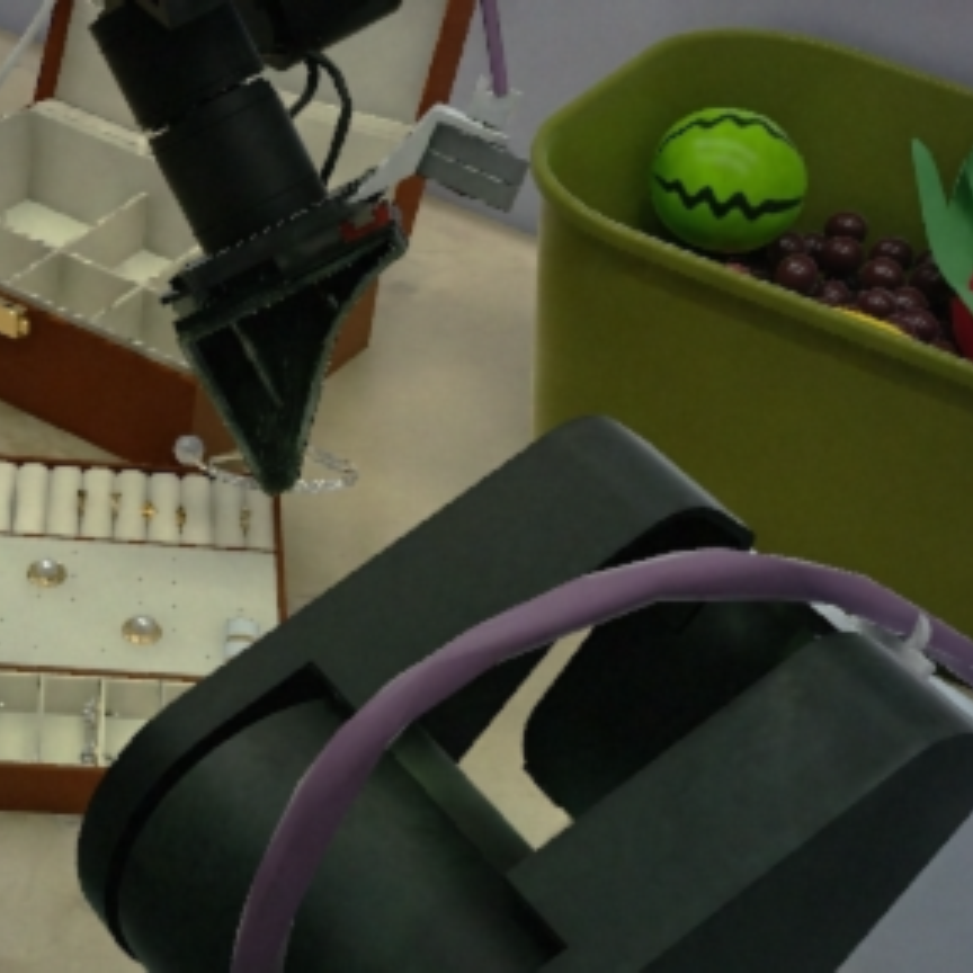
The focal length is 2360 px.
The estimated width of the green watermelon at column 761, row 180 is 8 centimetres.
